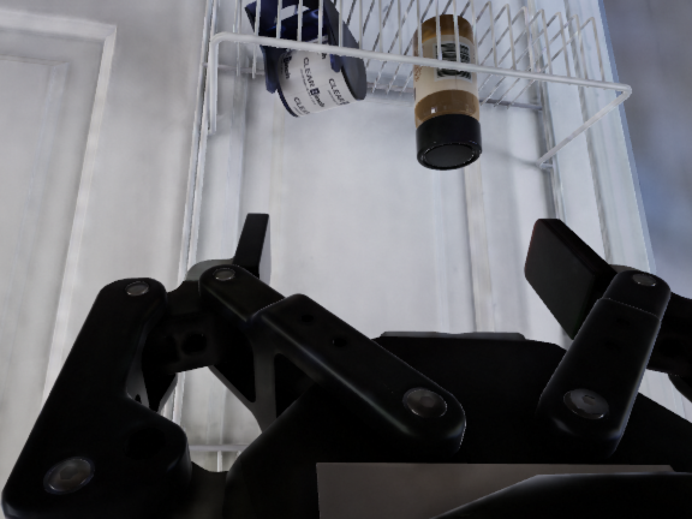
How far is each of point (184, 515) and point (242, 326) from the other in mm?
38

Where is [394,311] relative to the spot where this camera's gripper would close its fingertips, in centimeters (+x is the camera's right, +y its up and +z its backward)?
(2.1, -5.4, -22.1)

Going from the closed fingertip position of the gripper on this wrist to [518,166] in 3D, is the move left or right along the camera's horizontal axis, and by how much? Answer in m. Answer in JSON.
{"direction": "right", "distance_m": 0.139}

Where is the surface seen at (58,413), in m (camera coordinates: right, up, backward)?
(-0.044, -0.024, -0.074)

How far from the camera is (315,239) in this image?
15.66 inches

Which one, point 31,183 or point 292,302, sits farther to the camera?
point 31,183

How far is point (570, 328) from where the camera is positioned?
14.0cm

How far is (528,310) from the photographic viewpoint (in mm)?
416

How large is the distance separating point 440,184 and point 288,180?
13.6 centimetres

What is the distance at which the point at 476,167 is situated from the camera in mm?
450

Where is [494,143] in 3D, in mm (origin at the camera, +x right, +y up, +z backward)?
(135, 106, -458)

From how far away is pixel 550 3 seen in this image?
1.726 ft

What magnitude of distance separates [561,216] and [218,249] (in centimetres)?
28.0

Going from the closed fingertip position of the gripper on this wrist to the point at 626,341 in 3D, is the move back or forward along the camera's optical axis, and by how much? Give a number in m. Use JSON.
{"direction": "back", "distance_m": 0.081}

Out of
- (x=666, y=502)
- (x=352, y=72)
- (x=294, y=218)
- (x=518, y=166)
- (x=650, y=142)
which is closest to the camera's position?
(x=666, y=502)

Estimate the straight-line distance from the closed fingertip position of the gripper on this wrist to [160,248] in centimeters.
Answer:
24.8

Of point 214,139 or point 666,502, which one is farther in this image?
point 214,139

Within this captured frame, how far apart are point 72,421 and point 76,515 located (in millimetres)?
16

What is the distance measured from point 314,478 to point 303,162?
0.365 meters

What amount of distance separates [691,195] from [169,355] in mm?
987

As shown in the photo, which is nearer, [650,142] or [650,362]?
[650,362]

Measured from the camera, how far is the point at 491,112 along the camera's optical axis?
46.8 centimetres

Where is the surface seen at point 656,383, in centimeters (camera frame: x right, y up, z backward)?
(28.2, -11.3, -46.4)

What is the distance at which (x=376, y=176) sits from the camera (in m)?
0.427

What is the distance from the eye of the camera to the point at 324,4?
1.074 feet

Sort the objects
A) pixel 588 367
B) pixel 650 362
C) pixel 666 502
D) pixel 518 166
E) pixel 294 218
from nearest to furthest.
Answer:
1. pixel 666 502
2. pixel 588 367
3. pixel 650 362
4. pixel 294 218
5. pixel 518 166

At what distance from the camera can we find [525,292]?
42.0 cm
